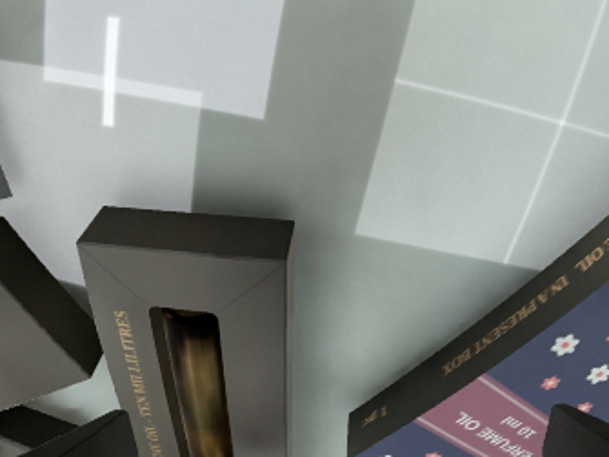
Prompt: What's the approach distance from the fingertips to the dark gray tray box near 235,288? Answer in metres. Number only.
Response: 0.040

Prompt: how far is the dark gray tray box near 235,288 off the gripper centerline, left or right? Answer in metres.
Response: 0.027 left

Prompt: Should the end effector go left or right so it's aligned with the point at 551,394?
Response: right

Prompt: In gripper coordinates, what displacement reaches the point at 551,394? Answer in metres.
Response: 0.065 right, 0.022 down, 0.041 forward

